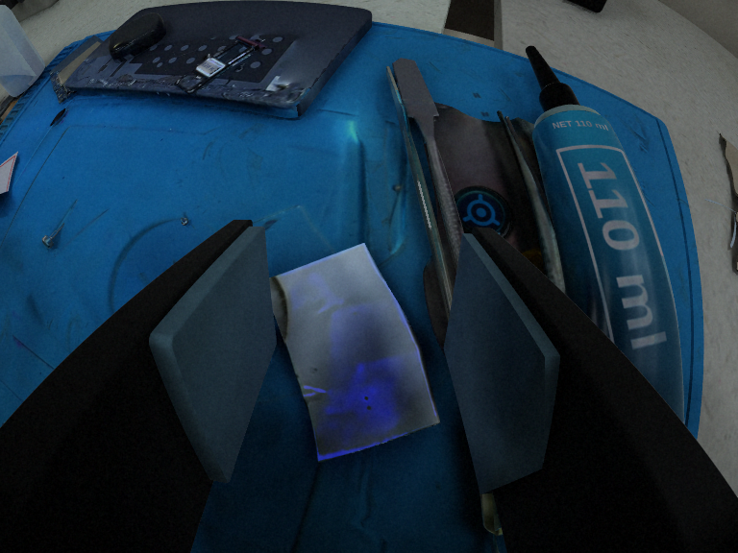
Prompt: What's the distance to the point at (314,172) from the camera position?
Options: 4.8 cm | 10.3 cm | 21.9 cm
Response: 10.3 cm

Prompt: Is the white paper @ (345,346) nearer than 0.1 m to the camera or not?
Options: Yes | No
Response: Yes

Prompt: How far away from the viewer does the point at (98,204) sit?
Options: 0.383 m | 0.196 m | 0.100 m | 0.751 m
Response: 0.100 m

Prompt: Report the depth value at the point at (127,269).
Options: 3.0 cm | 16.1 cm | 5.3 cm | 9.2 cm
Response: 9.2 cm

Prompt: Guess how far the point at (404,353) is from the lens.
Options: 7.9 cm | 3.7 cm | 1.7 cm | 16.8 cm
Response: 7.9 cm

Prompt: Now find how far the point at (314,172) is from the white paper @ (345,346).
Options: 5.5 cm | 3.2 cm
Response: 5.5 cm

